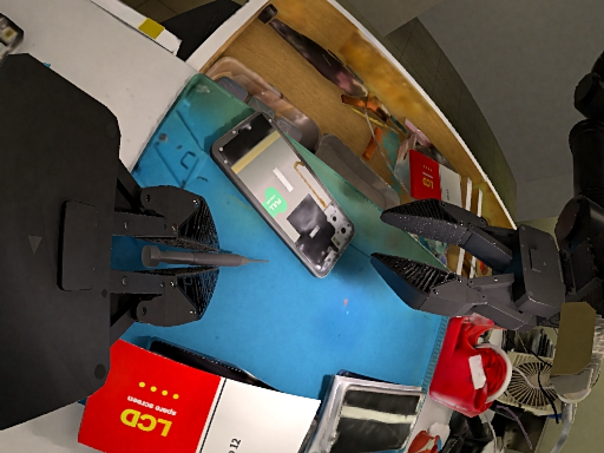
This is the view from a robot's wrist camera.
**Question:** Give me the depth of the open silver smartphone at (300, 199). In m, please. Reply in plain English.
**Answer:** 0.265 m.

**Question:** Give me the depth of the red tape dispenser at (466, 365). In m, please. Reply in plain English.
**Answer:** 0.348 m.

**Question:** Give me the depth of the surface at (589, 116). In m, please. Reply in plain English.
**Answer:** 0.289 m.

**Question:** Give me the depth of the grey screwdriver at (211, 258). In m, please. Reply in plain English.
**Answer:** 0.191 m.

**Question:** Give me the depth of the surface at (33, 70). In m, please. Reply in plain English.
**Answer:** 0.039 m.

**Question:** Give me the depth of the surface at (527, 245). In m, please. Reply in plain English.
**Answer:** 0.201 m.

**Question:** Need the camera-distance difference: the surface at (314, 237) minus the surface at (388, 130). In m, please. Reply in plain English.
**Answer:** I'd say -0.251 m.

